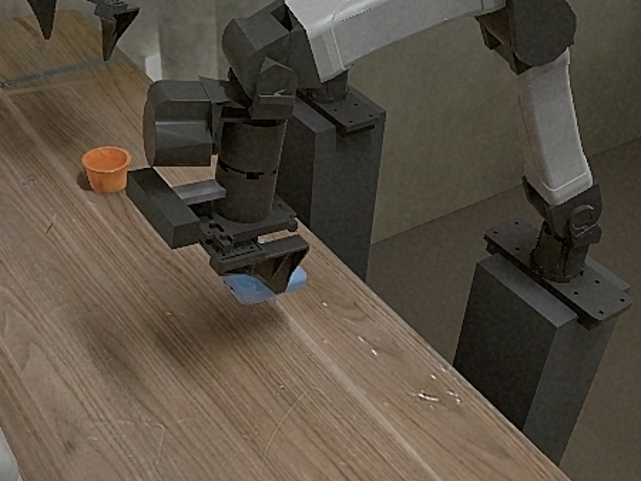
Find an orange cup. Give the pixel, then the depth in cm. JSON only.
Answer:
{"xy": [113, 178], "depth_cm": 109.2}

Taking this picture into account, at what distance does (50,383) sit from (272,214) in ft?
0.948

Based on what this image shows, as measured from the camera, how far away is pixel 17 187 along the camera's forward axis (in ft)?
3.634

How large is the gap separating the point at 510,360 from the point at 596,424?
1048 millimetres

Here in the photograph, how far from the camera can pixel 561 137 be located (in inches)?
33.69

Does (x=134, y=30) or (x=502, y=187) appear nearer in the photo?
(x=134, y=30)

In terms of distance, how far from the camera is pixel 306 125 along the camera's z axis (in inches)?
50.47

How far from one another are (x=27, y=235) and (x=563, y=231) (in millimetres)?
645

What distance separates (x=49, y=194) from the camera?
1100 mm

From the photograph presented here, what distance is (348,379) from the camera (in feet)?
2.866

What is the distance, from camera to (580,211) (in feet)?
2.992

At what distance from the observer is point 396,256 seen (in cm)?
242.5

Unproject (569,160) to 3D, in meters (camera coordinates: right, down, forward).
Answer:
(0.269, -0.087, 0.879)

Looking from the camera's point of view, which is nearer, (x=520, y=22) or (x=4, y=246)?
(x=520, y=22)

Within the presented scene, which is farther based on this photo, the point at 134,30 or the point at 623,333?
the point at 623,333

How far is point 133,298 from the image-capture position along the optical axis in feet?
3.129

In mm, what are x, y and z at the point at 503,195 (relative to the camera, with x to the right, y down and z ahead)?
(610, -149, 2710)

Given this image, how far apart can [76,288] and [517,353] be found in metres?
0.544
